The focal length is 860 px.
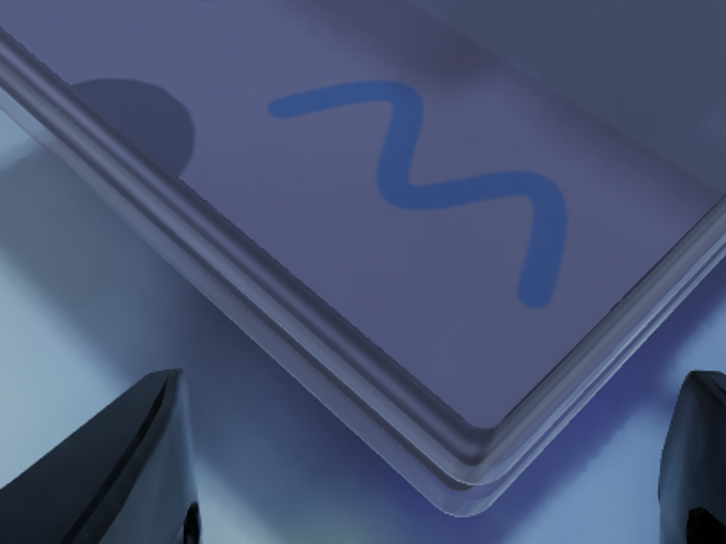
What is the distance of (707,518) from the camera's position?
0.248 ft

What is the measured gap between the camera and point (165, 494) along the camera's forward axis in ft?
0.201

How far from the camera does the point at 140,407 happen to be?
0.217 feet

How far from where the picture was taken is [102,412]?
6.5cm

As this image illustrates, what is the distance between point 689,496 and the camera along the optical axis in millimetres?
74

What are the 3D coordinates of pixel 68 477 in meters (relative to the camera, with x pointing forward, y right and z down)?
(0.053, -0.018, 0.013)

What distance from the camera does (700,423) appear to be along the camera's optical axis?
0.074 metres

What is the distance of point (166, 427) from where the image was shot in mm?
62

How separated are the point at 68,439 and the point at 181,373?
1.7 centimetres

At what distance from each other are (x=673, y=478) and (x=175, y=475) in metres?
0.045

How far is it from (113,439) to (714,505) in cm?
4.7

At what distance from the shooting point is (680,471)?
3.04 inches

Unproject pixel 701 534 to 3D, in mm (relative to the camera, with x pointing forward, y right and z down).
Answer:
(77, 29, 23)

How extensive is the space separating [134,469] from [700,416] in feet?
0.156

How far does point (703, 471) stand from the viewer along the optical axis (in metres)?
0.072

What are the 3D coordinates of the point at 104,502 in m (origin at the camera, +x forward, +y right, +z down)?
(0.049, -0.015, 0.013)
